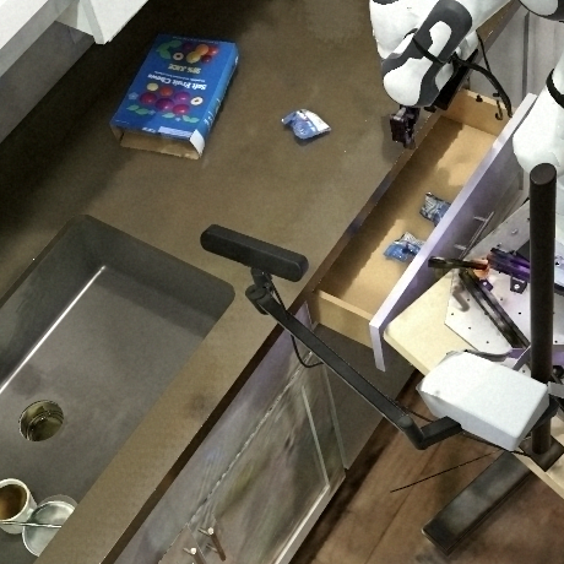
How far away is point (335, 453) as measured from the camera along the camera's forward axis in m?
2.710

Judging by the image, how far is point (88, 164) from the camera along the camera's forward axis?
2.420 metres

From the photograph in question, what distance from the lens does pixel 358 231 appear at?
96.24 inches

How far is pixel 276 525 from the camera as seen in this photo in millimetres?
2607

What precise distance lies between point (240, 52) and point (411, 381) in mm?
1009

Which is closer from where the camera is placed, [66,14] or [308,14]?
[66,14]

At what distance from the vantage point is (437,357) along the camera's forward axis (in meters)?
2.125

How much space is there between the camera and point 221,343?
214.6cm

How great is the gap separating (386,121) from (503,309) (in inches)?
18.46

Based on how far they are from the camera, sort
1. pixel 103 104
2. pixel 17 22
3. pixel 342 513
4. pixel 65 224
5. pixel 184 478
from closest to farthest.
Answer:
pixel 17 22
pixel 184 478
pixel 65 224
pixel 103 104
pixel 342 513

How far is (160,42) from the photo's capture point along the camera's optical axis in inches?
98.37

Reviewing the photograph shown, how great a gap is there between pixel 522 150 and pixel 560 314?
0.394 m

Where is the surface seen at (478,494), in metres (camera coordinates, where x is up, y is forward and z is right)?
(-0.482, 2.829, 0.446)

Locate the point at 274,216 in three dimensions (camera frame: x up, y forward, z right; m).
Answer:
(0.120, 2.284, -0.015)

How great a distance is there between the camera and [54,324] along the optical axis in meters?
2.445

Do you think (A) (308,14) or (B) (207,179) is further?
(A) (308,14)

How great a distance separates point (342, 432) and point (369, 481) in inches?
13.28
